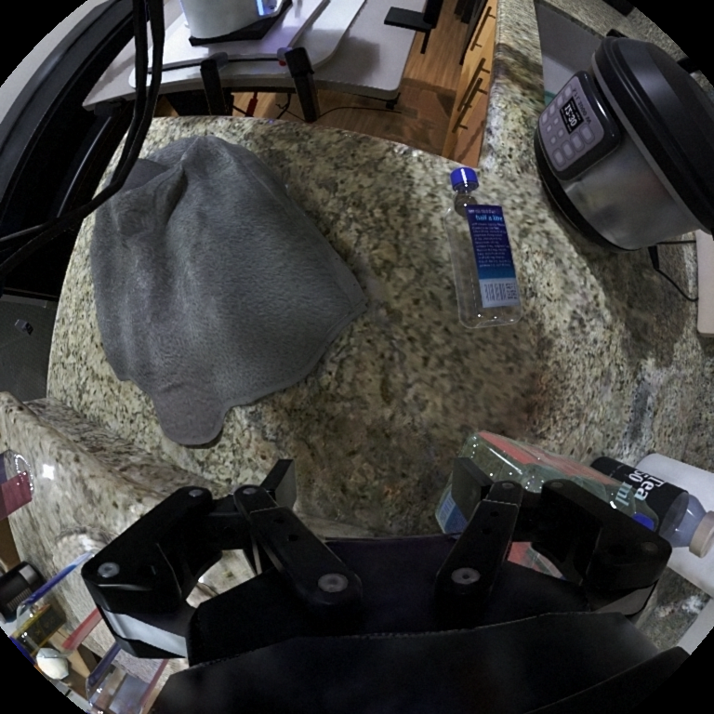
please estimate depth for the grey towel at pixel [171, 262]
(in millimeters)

283mm.

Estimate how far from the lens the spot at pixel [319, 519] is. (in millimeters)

330mm.

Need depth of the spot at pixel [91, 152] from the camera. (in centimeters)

64.4cm.

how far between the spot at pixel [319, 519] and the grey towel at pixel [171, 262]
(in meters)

0.338m.

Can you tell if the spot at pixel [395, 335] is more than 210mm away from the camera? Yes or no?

Yes.

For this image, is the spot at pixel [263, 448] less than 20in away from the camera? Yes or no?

Yes.

